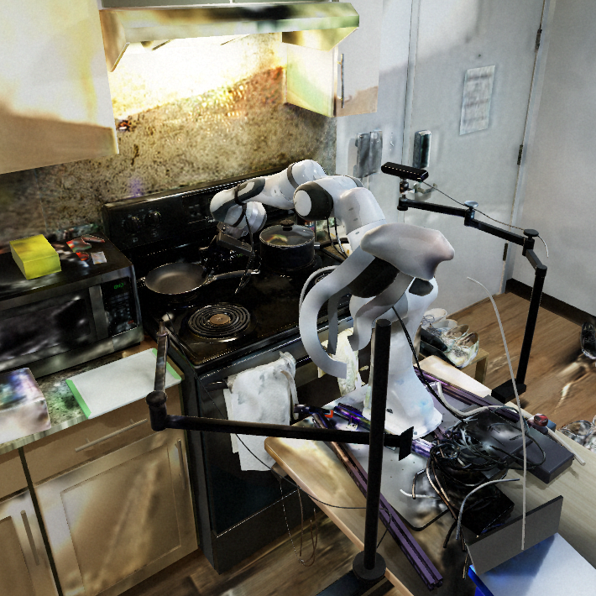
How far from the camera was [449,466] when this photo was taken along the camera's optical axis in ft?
4.873

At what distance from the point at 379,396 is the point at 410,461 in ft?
1.838

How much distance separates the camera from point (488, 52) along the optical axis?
2.889m

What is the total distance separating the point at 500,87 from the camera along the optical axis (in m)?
3.051

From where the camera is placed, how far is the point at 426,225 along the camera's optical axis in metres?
3.152

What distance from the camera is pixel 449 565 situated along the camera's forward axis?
51.23 inches

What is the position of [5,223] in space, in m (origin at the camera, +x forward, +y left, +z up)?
(1.891, 0.910, 0.234)

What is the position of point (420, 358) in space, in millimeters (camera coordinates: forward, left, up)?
(2500, -515, -248)

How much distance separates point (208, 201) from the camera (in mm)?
2169

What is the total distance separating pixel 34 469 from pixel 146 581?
77.1 cm

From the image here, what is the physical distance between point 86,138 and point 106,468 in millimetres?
932

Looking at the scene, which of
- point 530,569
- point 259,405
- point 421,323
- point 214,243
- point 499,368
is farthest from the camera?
point 499,368

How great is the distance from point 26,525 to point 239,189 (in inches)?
42.13

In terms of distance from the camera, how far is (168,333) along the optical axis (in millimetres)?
1443

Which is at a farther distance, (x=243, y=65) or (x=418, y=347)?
(x=418, y=347)

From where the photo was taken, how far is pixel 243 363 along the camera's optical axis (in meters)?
1.791

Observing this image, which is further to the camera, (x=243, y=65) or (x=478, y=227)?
(x=243, y=65)
